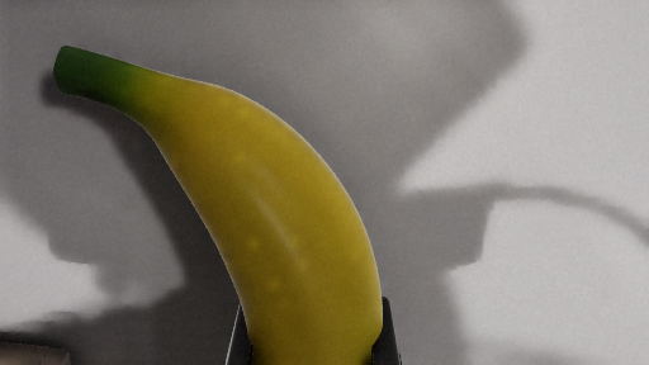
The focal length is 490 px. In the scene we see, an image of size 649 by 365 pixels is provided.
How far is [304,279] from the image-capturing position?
0.10 meters

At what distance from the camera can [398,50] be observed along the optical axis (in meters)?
0.13

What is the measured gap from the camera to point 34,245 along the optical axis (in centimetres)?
16.5

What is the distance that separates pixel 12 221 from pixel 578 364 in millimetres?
212

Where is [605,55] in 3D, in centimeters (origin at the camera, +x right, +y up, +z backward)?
(7.5, 3.4, -13.1)

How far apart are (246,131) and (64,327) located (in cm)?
13.7

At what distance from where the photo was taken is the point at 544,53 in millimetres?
131

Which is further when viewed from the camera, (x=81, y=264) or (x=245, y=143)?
(x=81, y=264)

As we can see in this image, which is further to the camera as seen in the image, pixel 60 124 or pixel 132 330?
pixel 132 330

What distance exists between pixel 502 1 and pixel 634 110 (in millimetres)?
52

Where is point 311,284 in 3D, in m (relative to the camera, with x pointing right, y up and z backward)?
(-0.003, -0.022, -0.106)

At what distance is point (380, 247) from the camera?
163mm

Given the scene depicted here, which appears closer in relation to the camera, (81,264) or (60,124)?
(60,124)

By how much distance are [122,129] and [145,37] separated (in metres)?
0.03

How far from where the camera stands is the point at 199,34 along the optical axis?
12.9cm

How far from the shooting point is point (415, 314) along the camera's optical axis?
178 millimetres

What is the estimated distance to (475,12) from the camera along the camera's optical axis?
0.412 feet

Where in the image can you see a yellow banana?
(282, 227)
